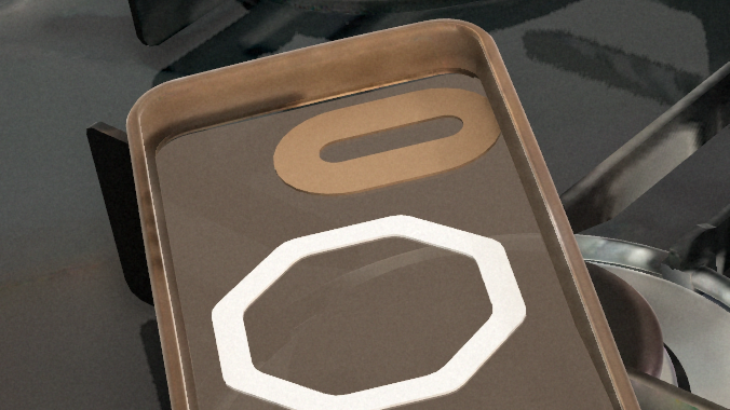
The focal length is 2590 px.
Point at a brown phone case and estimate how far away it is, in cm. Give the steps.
Location: (474, 309)
Endpoints: (150, 279), (563, 210)
Size in the image = √((563 - 150)² + (279 - 210)²) = 419 px
Physical size ≈ 7.5 cm
Depth = focal length × physical size / size in the image = 2590 × 7.5 / 419 = 46.4 cm
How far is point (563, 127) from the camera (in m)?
0.589
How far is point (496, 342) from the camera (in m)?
0.447
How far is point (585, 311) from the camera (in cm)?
43.7
